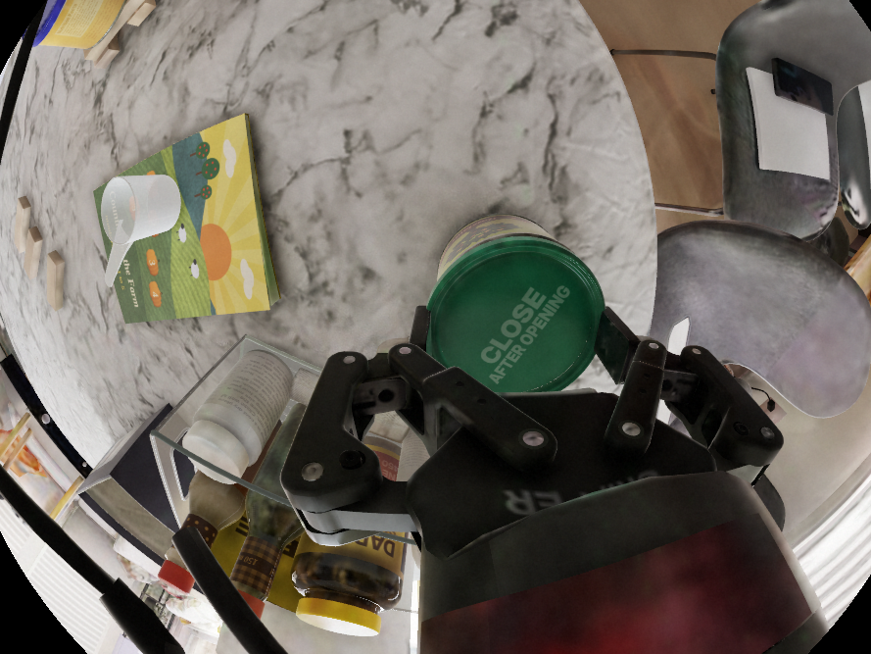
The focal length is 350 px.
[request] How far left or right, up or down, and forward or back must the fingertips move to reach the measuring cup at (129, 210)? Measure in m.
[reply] 0.270 meters to the left, 0.068 meters up and 0.032 meters forward
